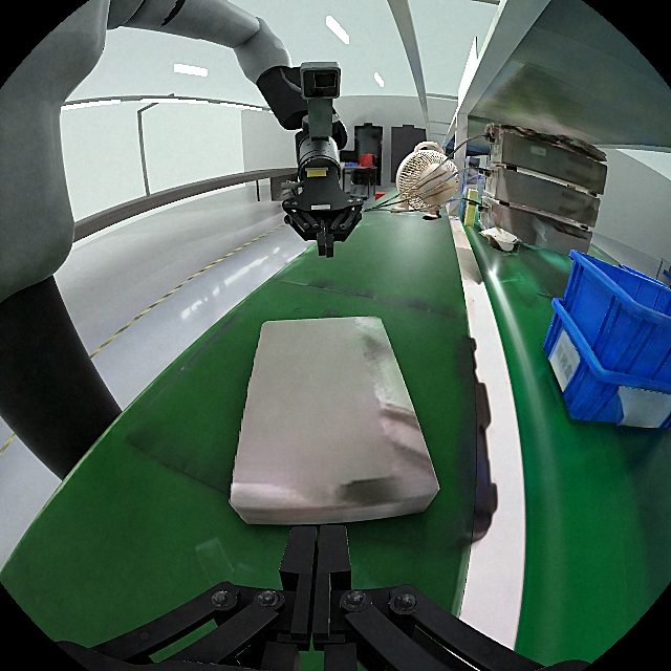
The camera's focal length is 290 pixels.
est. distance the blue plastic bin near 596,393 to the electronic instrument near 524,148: 69.0 cm
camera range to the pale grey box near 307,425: 17.9 cm
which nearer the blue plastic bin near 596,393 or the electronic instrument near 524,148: the blue plastic bin
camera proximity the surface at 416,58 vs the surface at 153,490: the surface at 153,490
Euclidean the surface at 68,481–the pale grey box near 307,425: 21.7 cm
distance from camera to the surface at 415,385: 24.8 cm
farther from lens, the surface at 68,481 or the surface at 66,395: the surface at 66,395
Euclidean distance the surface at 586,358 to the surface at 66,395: 45.8 cm
